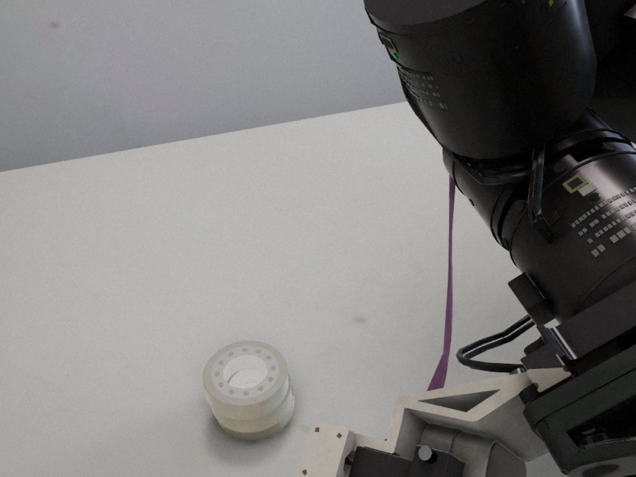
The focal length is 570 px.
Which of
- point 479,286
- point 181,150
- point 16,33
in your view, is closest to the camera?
point 479,286

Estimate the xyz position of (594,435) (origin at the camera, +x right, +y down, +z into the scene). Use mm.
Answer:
(66, 47, 135)

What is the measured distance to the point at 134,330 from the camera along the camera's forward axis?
0.405m

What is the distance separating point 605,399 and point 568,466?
0.018 meters

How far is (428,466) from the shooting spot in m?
0.167

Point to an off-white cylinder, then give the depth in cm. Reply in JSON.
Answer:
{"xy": [230, 395], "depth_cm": 31.0}

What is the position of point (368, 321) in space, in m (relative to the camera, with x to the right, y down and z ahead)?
(0.037, 0.060, 0.411)

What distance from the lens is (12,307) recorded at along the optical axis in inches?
16.77

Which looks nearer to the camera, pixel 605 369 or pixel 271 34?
pixel 605 369

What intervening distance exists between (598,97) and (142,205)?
42.1 cm

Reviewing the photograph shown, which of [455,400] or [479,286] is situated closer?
[455,400]

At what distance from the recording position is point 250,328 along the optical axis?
0.406 meters

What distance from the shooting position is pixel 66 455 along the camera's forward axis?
0.325 metres

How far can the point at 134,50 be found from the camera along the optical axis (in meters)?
1.601

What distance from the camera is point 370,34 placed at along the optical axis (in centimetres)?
183.8

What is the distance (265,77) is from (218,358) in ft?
5.150

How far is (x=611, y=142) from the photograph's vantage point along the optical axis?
0.189 metres

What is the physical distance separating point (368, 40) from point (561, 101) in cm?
178.5
